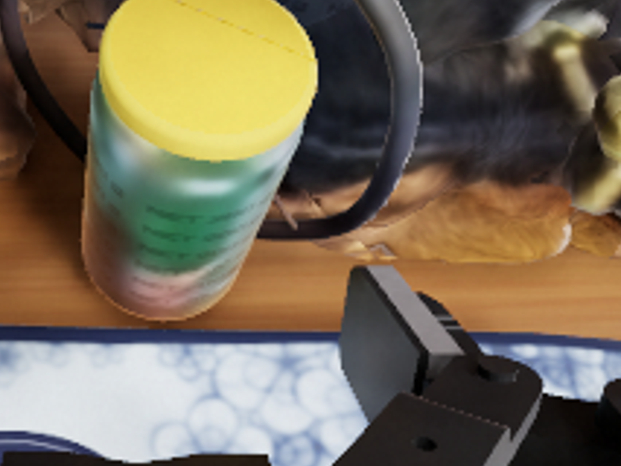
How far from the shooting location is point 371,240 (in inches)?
14.08

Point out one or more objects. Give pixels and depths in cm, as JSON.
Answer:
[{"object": "jar", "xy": [155, 269], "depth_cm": 27.4}]

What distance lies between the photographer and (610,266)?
394 mm

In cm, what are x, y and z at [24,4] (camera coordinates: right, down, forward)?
(-14.1, -11.2, 37.5)

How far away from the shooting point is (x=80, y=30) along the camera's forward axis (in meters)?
0.378

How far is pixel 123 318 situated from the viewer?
0.310m

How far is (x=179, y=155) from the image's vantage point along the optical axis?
0.225 meters

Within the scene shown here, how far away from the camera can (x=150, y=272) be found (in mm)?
276

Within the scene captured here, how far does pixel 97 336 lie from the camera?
0.781 feet

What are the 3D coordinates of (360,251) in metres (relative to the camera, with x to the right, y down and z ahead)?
(0.018, 0.009, 0.358)

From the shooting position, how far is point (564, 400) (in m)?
0.120
